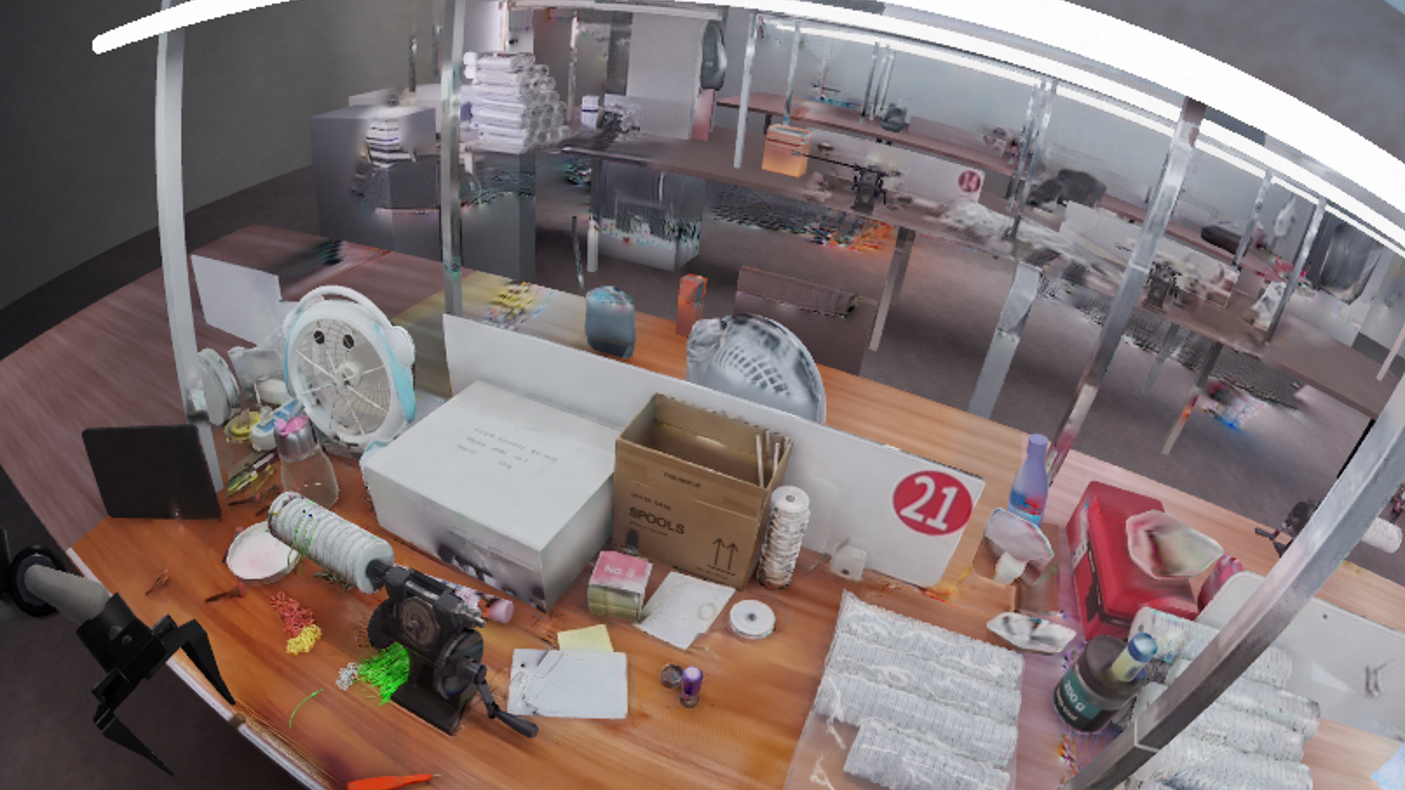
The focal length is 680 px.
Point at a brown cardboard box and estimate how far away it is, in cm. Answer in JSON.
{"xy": [689, 496], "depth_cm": 81.3}
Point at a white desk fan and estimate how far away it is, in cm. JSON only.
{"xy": [346, 398], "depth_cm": 90.6}
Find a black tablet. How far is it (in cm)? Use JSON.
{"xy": [164, 490], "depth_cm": 77.6}
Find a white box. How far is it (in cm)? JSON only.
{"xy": [499, 567], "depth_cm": 79.0}
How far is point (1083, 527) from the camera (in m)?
0.98
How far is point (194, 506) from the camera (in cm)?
79.9
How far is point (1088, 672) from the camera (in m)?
0.71
